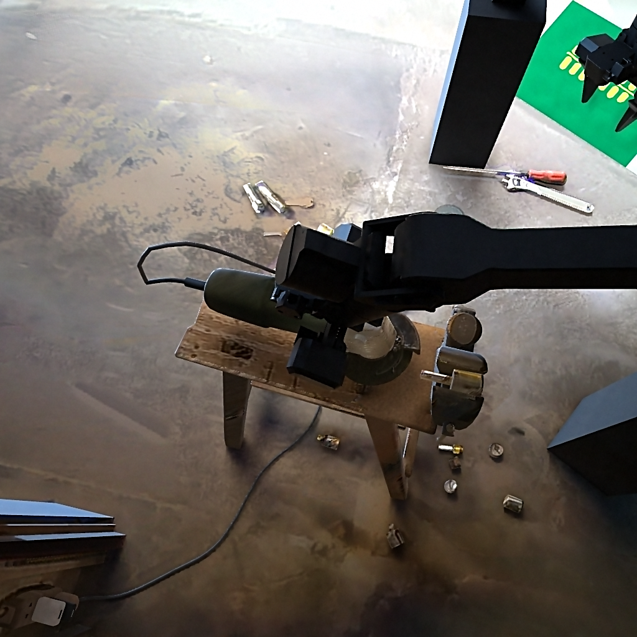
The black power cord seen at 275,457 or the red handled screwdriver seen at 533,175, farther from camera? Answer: red handled screwdriver
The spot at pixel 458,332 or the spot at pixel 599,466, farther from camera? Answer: spot at pixel 599,466
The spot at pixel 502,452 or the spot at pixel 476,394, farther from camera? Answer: spot at pixel 502,452
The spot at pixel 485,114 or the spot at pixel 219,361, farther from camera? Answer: spot at pixel 485,114
